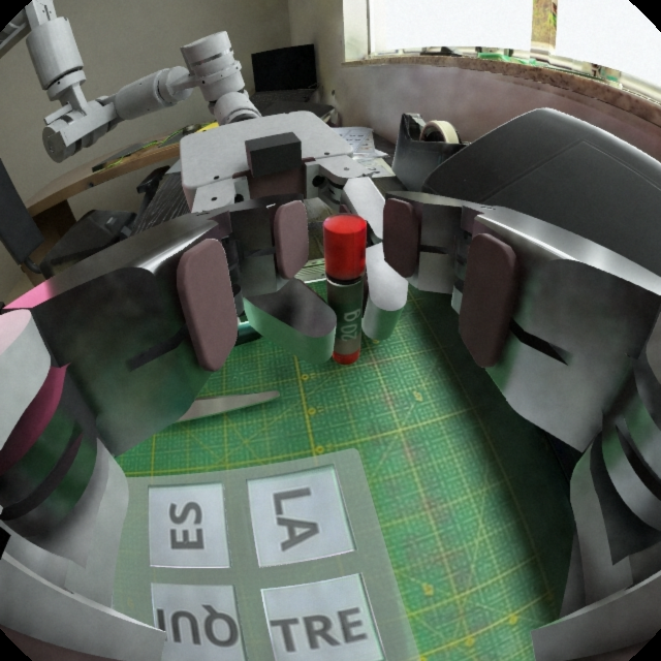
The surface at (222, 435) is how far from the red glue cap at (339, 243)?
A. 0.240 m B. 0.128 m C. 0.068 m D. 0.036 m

B

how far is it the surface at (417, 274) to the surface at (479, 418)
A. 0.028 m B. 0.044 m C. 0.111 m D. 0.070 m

C

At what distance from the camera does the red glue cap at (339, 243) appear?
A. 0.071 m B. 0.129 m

B

